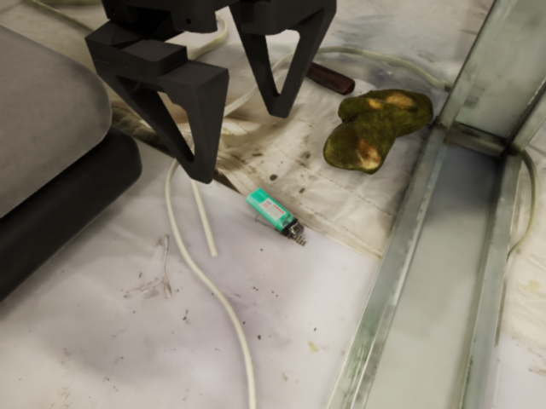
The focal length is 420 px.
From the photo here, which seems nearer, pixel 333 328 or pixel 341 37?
pixel 333 328

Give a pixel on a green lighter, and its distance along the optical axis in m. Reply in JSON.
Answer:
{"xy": [273, 216], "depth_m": 0.501}

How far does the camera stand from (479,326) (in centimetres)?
42.2

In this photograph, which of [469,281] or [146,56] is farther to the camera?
[469,281]

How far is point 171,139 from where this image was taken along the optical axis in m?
0.22

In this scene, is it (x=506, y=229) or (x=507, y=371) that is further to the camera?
(x=506, y=229)

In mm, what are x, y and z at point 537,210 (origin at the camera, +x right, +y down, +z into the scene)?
(338, 7, 541)

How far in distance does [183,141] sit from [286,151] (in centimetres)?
36.6

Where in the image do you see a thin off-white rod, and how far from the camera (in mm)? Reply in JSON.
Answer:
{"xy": [212, 244], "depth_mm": 474}

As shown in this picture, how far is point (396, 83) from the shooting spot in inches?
27.93

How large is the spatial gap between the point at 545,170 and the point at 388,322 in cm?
36.0

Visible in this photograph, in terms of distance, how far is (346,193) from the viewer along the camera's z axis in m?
0.55

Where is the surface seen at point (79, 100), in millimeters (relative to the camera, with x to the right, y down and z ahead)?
(-164, -88, 358)

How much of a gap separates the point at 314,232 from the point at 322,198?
5.6 centimetres

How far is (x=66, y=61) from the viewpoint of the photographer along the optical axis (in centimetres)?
36.4

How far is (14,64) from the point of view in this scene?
13.82 inches

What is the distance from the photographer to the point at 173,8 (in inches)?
6.61

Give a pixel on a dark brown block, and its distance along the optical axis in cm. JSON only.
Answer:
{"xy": [325, 80], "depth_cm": 66.9}

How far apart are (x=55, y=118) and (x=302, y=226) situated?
0.911ft

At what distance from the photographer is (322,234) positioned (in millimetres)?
505
